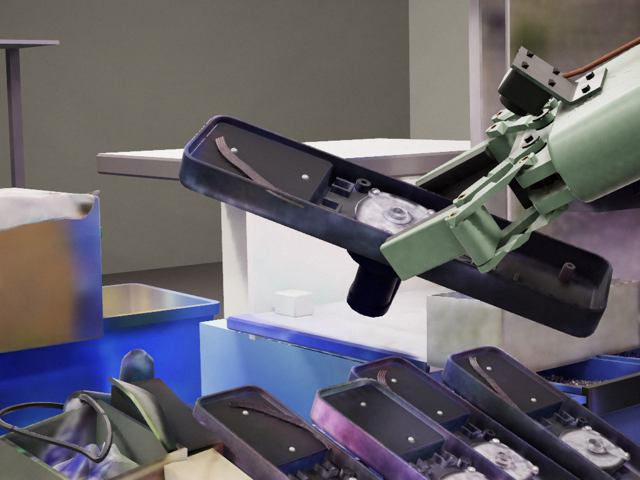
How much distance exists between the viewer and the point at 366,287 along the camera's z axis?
71.3cm

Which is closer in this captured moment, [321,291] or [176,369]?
[321,291]

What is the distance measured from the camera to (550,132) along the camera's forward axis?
2.022 ft

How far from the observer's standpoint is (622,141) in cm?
58.8

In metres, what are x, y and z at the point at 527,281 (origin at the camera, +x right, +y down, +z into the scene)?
(0.116, 0.023, 0.701)

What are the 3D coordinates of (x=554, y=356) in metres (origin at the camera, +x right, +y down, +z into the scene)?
(0.207, 0.103, 1.106)

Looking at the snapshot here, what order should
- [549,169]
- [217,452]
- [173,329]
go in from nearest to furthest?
[549,169]
[217,452]
[173,329]

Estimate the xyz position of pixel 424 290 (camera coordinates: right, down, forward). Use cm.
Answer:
(15.3, 7.5, 185.1)

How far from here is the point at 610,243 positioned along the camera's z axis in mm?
1322

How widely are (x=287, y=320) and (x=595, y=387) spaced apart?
0.670m

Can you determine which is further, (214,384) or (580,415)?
(214,384)

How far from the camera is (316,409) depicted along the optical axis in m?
0.823

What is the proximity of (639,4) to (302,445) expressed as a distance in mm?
733

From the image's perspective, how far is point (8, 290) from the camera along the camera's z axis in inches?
85.61

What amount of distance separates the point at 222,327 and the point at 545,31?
1044 millimetres

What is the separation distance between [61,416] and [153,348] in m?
1.637

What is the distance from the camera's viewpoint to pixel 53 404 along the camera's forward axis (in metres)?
0.867

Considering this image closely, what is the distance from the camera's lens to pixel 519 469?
2.770ft

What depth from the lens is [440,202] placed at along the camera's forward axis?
0.720 metres

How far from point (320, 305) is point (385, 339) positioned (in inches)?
10.28

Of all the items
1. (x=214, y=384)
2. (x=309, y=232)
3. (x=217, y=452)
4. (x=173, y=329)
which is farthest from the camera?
(x=173, y=329)

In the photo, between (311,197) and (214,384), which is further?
(214,384)

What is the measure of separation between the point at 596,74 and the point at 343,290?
1.147m
